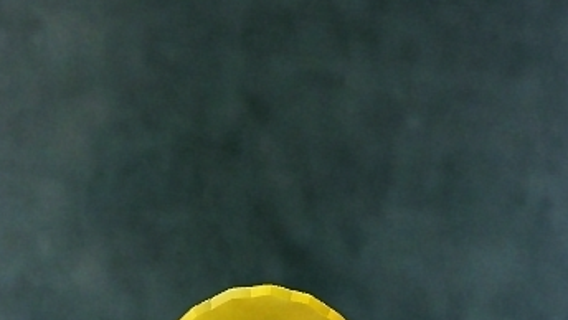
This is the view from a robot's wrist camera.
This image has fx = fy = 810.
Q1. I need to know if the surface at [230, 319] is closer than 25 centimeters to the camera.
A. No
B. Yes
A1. B. Yes

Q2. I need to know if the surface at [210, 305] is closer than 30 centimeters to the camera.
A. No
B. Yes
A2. B. Yes

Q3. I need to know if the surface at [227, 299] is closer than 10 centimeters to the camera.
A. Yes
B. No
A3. B. No

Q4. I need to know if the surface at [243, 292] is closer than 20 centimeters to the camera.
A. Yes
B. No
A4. A. Yes

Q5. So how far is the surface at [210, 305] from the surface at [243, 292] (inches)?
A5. 0.2 inches.

